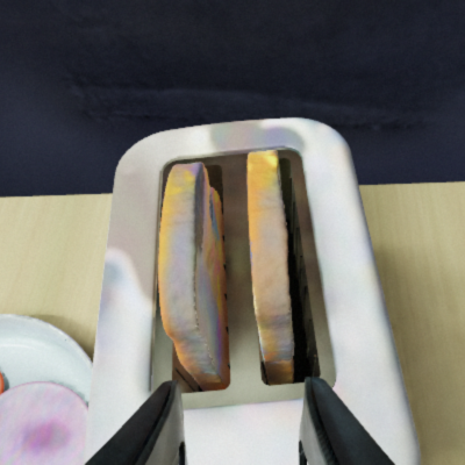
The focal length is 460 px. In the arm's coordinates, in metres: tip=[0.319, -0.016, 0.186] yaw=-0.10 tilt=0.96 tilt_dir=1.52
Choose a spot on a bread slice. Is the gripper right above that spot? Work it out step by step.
Bread slice: at (281, 370)
Where the gripper would land: (264, 451)
Gap right in the image ≈ 0.008 m
Gap up in the image ≈ 0.037 m
Image right, in the arm's axes = (cos(yaw), sin(yaw)) = (cos(-0.10), sin(-0.10)) = (0.995, -0.100)
Image up, in the arm's axes = (-sin(yaw), cos(yaw)) = (0.100, 0.995)
Move = gap right · image right + gap up · image up = 0.008 · (0.995, -0.100) + 0.037 · (0.100, 0.995) = (0.012, 0.036) m
New position = tip + move = (0.319, -0.016) + (0.012, 0.036) = (0.331, 0.020) m
Length of the move = √(0.012² + 0.036²) = 0.038 m
Lined up (within 0.02 m)? 0.038 ≥ 0.02, so no
